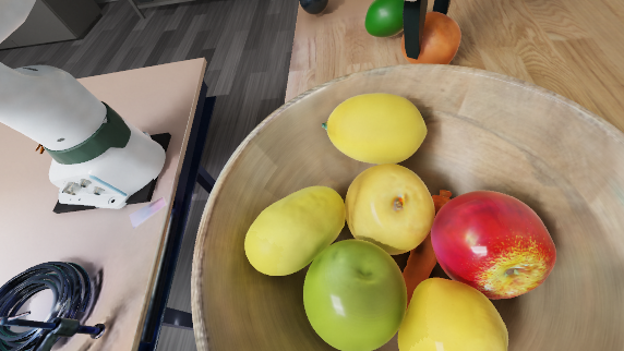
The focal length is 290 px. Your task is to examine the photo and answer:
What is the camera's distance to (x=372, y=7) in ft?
1.461

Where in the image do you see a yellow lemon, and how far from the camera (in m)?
[384,116], 0.235 m

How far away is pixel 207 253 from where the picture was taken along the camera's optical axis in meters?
0.215

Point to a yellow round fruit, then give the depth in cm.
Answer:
(391, 204), 22.2 cm

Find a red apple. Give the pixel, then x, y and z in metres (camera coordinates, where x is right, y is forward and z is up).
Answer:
(502, 265), at (0.124, 0.184, -0.058)

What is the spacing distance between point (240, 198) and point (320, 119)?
11.1 cm

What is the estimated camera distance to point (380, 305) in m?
0.186

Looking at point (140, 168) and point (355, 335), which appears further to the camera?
point (140, 168)

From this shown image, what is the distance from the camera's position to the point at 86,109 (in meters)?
0.473

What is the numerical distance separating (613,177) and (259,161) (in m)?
0.269

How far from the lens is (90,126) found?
48.2cm

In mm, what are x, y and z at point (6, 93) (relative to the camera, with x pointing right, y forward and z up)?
(-388, 382, 105)

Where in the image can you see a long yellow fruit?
[271, 250]

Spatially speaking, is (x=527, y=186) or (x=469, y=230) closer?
(x=469, y=230)

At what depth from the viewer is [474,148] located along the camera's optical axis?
27.0 cm

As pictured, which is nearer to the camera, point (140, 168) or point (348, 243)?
point (348, 243)

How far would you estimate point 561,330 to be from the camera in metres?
0.189

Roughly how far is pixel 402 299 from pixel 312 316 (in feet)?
0.205

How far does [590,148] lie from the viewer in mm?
202

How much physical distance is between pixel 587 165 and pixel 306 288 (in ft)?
0.742

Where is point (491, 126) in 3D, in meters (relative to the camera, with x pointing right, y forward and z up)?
(0.164, 0.257, 0.044)
